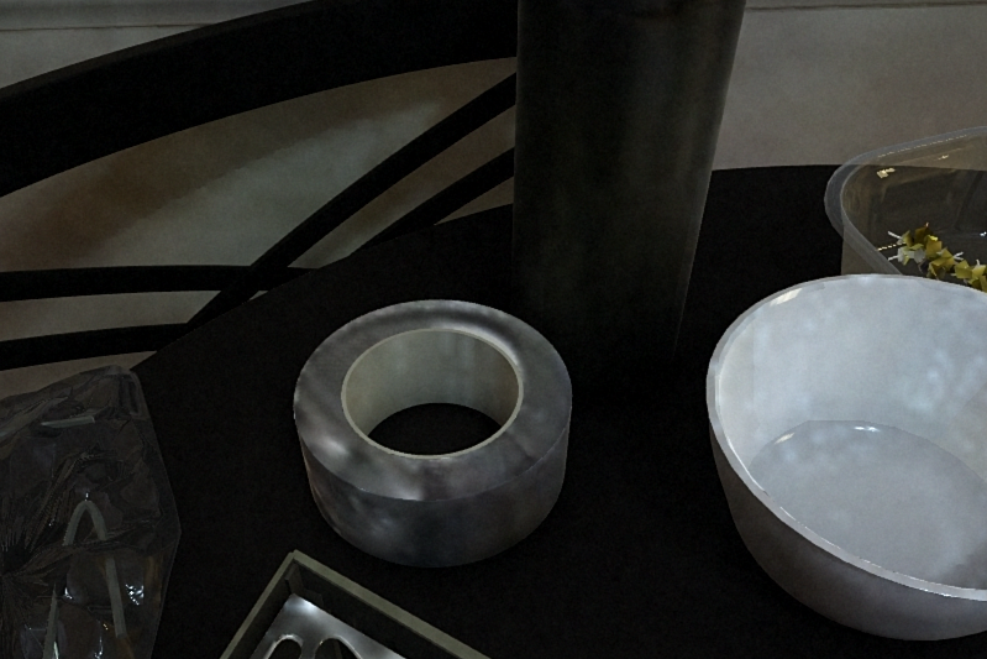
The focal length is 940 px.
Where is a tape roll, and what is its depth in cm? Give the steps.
Location: (461, 488)
Edge pixels: (298, 433), (567, 433)
Size in pixels = 567 - 298 = 269 px
True size: about 11.3 cm
Distance from the camera = focal length * true size / size in pixels = 940 * 11.3 / 269 = 39.5 cm
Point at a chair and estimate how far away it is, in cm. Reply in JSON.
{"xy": [85, 99], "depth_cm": 49.8}
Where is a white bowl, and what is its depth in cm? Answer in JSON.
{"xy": [818, 397], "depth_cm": 43.5}
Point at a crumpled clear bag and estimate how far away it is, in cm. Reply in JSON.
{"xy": [67, 570], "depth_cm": 37.0}
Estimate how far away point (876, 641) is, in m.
0.378
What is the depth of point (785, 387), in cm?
42.7
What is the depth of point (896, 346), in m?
0.421
